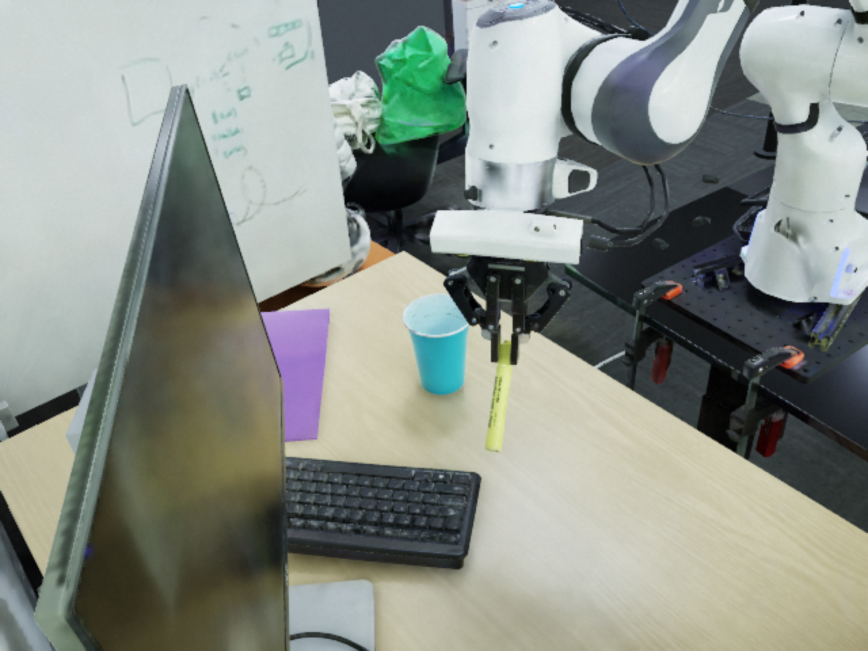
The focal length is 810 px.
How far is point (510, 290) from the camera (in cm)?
82.9
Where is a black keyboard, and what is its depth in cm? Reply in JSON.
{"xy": [436, 517], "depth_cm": 92.9}
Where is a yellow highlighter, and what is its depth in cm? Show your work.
Location: (503, 381)
Opposite edges: (492, 451), (504, 365)
Size in pixels = sqrt((504 - 492)^2 + (451 - 365)^2) = 87 px
Real size ≈ 9.3 cm
Distance = focal length * real size / size in pixels = 810 * 9.3 / 87 = 86.6 cm
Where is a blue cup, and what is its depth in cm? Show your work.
Location: (438, 319)
Opposite edges: (428, 295), (455, 391)
Size in pixels = sqrt((455 - 428)^2 + (391 - 295)^2) = 100 px
Real size ≈ 13.9 cm
Distance = focal length * real size / size in pixels = 810 * 13.9 / 100 = 112.6 cm
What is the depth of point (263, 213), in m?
1.449
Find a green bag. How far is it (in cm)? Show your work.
Location: (410, 114)
Opposite edges: (404, 38), (424, 136)
Size in pixels = sqrt((424 - 404)^2 + (136 - 38)^2) = 100 px
Real size ≈ 29.0 cm
Distance = focal length * real size / size in pixels = 810 * 29.0 / 100 = 234.9 cm
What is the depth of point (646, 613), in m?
0.843
